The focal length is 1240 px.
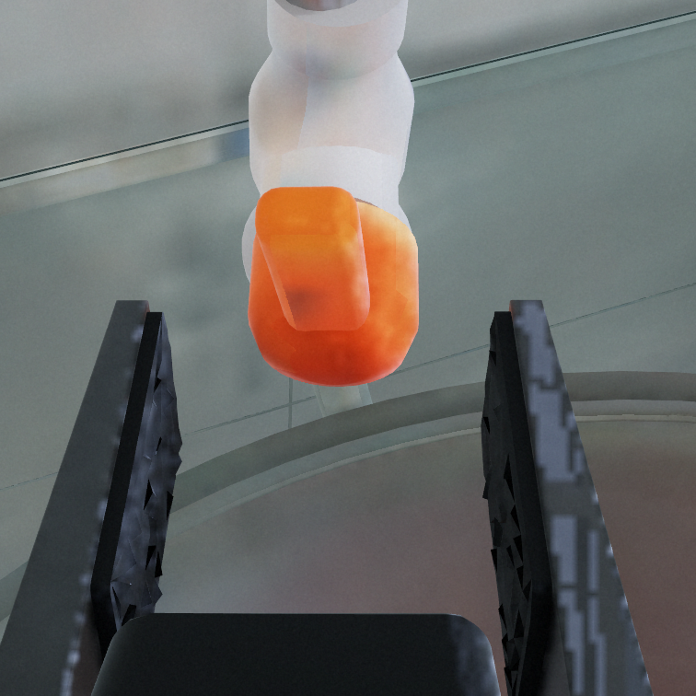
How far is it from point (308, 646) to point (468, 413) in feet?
0.67

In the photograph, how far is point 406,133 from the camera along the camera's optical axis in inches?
9.75

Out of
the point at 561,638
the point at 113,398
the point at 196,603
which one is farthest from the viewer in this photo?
the point at 196,603

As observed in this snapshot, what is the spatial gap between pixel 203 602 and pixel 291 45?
12.4cm

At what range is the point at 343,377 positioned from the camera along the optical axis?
0.24 m

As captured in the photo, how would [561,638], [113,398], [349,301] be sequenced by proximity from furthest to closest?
[349,301]
[113,398]
[561,638]

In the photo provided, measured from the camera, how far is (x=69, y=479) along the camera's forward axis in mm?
132

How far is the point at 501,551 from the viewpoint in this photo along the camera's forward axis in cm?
14.3

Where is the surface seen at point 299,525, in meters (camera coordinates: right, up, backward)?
(-0.011, -0.039, -0.276)

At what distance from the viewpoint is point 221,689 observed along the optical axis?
0.227 feet

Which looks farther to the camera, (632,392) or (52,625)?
(632,392)

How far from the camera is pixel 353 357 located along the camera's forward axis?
22.9 cm

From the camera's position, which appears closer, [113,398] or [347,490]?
[113,398]

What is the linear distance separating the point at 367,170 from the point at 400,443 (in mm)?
66

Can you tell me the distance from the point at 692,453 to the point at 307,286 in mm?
124

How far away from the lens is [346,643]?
74 millimetres

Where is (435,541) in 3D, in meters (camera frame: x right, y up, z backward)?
(0.021, -0.045, -0.291)

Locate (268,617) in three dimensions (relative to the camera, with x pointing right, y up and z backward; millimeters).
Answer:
(-5, -17, -77)

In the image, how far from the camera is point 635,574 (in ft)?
0.99

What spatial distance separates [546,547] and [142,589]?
0.04m

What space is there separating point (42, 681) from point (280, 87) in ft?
0.49

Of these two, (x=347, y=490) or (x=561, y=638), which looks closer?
(x=561, y=638)

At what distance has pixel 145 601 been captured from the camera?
5.52 inches
